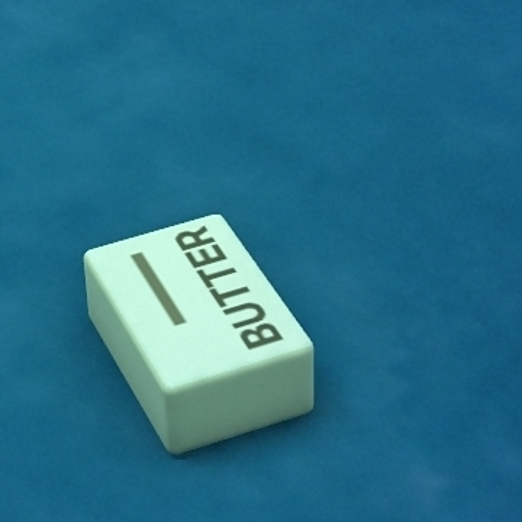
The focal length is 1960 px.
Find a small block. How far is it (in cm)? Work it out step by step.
Position in the image: (195, 351)
Edge pixels: (123, 375), (272, 288)
Span in pixels = √((272 - 123)² + (375 - 288)²) = 173 px
True span ≈ 2.9 cm
Depth = focal length · true span / span in pixels = 1960 · 2.9 / 173 = 32.9 cm
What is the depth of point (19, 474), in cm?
31.4
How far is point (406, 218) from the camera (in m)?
0.360
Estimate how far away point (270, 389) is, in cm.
31.3
